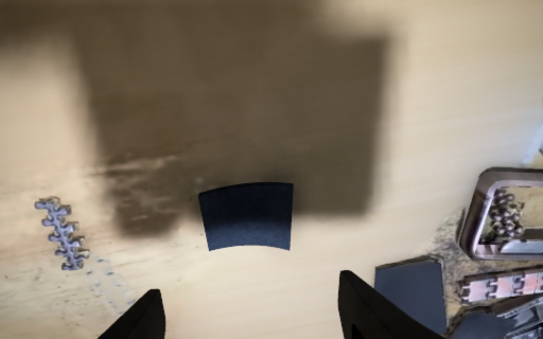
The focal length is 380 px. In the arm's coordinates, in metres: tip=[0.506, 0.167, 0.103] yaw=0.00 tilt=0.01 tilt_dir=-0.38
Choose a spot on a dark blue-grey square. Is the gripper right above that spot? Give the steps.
Dark blue-grey square: pixel (267, 210)
Where the gripper would land: (247, 217)
Gap right in the image ≈ 0.008 m
Gap up in the image ≈ 0.003 m
Image right, in the arm's axes = (cos(yaw), sin(yaw)) = (cos(0.00), sin(0.00)) = (1.000, 0.000)
Image up, in the arm's axes = (-sin(yaw), cos(yaw)) = (0.000, 1.000)
Move = gap right · image right + gap up · image up = 0.008 · (1.000, 0.000) + 0.003 · (0.000, 1.000) = (0.008, 0.003) m
Target = tip + move = (0.506, 0.167) + (0.008, 0.003) = (0.514, 0.170) m
Length of the move = √(0.008² + 0.003²) = 0.009 m
Lined up (within 0.02 m)? 0.009 < 0.02, so yes
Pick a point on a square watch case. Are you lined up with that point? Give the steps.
Square watch case: pixel (488, 181)
Where the gripper would land: (247, 217)
Gap right in the image ≈ 0.095 m
Gap up in the image ≈ 0.012 m
Image right, in the arm's axes = (cos(yaw), sin(yaw)) = (cos(0.00), sin(0.00)) = (1.000, 0.000)
Image up, in the arm's axes = (-sin(yaw), cos(yaw)) = (0.000, 1.000)
Move = gap right · image right + gap up · image up = 0.095 · (1.000, 0.000) + 0.012 · (0.000, 1.000) = (0.095, 0.012) m
Target = tip + move = (0.506, 0.167) + (0.095, 0.012) = (0.601, 0.179) m
Length of the move = √(0.095² + 0.012²) = 0.096 m
Lined up (within 0.02 m)? 0.096 ≥ 0.02, so no
